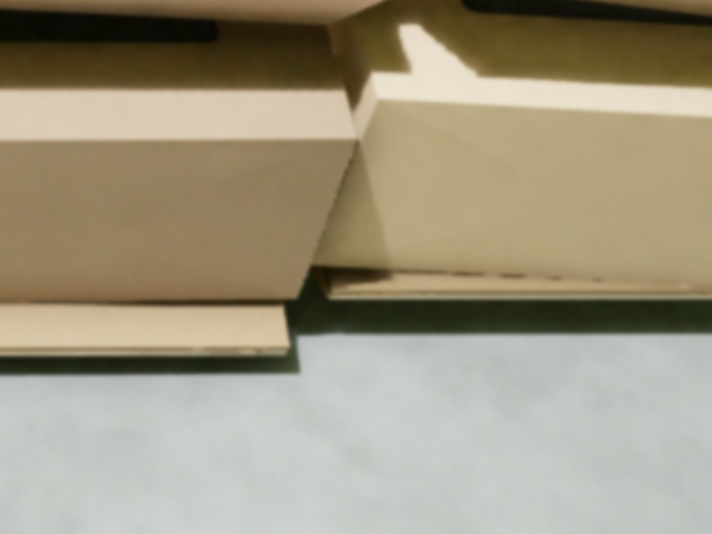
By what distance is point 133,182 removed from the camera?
0.20 metres

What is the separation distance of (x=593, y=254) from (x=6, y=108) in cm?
16.1

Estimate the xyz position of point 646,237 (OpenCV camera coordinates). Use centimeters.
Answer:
(7.2, -0.6, 26.7)

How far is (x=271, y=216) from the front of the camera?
0.733ft

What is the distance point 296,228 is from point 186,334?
1.64 inches

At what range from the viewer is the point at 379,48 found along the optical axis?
22.5 cm

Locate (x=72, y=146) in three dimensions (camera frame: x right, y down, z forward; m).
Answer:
(-0.061, -0.027, 0.192)

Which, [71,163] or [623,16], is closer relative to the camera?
[71,163]

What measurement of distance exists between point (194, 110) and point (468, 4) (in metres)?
0.08

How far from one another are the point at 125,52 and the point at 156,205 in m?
0.04

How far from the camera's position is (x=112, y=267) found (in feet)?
0.74

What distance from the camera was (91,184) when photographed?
0.20 meters

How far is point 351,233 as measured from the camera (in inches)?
9.71

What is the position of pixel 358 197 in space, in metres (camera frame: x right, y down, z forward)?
(-0.001, -0.017, 0.236)

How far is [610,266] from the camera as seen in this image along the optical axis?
27.5 cm

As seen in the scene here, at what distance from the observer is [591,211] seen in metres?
0.26

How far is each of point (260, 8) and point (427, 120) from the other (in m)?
0.04

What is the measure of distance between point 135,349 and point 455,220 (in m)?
0.09

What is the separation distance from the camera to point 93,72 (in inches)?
8.16
